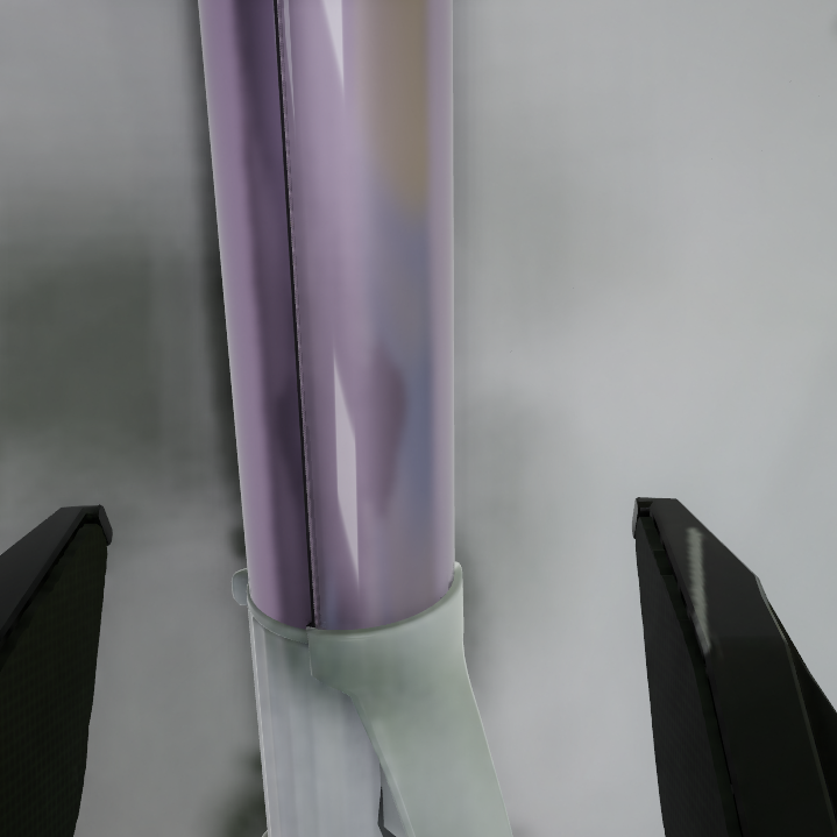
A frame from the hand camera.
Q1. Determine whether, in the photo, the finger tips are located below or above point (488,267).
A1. Below

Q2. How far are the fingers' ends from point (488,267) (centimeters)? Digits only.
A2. 5.1

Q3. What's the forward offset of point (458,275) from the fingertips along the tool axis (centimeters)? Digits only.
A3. 4.7

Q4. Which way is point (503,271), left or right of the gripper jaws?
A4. right

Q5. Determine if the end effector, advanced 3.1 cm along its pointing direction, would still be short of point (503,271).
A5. Yes

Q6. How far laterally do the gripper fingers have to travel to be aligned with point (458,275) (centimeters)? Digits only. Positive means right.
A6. 1.0

